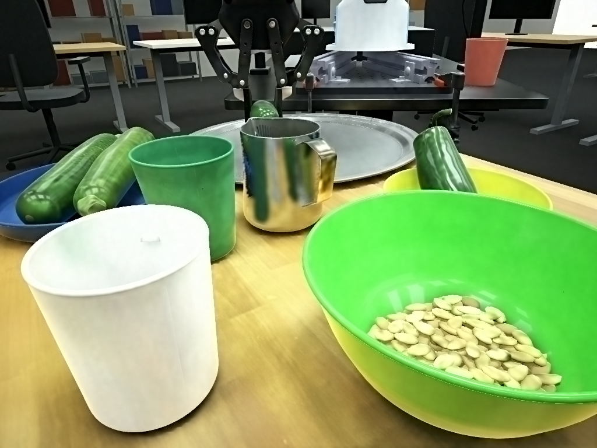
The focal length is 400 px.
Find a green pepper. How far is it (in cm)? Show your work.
Location: (435, 175)
Edge pixels: (416, 165), (458, 152)
Span in pixels = sqrt((458 - 416)^2 + (165 - 152)^2) = 44 px
Actual span ≈ 3.5 cm
Distance from the camera = focal length * actual span / span in pixels = 400 * 3.5 / 44 = 31.8 cm
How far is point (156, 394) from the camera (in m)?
0.171
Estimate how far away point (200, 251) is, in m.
0.163
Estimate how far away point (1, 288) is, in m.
0.287
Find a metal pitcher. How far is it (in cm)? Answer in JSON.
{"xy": [302, 182], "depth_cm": 33.0}
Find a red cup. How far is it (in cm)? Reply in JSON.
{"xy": [477, 68], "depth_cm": 80.8}
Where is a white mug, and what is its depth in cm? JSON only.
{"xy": [104, 314], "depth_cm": 14.4}
